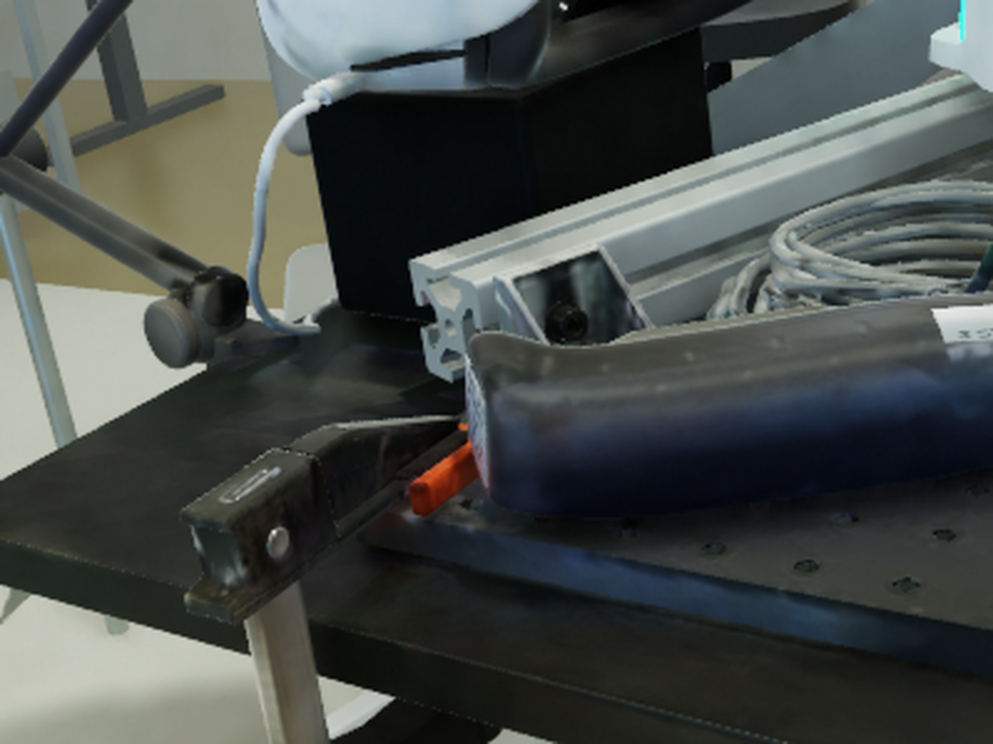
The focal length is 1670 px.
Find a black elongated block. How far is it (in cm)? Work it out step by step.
Location: (688, 416)
Endpoints: (938, 296), (957, 474)
Size in pixels = sqrt((957 - 938)^2 + (474 - 296)^2) = 179 px
True size: about 4.7 cm
Depth = focal length * true size / size in pixels = 1670 * 4.7 / 179 = 43.8 cm
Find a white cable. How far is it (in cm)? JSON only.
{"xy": [317, 312], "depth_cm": 65.1}
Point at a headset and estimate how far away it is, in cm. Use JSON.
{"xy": [449, 1], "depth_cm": 52.1}
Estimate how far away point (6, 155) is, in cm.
74.2
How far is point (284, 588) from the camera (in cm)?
41.7
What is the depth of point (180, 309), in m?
0.630
